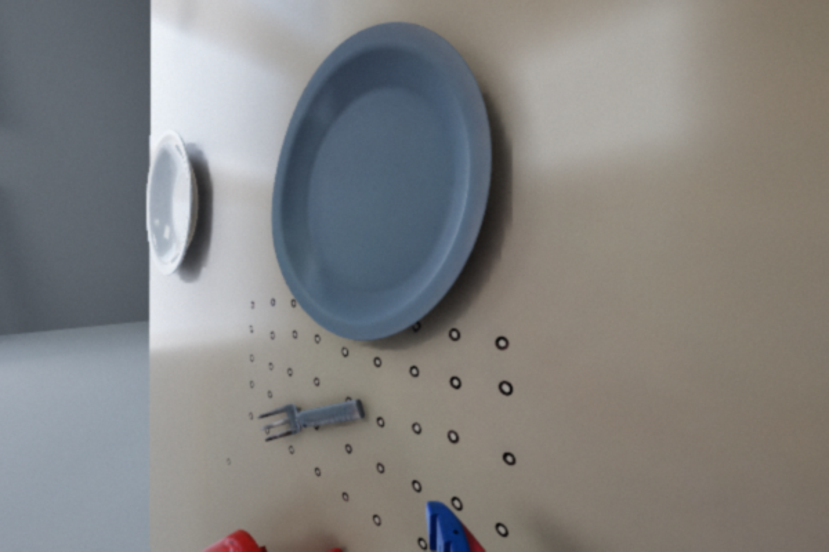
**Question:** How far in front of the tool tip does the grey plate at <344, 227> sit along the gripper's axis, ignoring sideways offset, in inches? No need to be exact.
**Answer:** 4 in.

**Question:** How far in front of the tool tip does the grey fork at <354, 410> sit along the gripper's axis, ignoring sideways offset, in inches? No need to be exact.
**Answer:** 4 in.

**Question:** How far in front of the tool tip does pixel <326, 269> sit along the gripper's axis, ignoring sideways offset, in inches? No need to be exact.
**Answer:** 5 in.

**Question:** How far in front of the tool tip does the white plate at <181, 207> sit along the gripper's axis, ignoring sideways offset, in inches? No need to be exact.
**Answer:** 13 in.

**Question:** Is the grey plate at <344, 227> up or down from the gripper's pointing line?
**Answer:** Up.

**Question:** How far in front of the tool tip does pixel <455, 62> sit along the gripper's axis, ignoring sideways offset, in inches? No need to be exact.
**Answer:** 2 in.

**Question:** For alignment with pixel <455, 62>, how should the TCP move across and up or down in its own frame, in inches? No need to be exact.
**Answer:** Right by 1 in; up by 6 in.

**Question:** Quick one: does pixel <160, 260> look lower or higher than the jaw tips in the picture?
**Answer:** Higher.

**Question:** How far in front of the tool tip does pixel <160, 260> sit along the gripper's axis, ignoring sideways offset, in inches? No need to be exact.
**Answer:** 13 in.

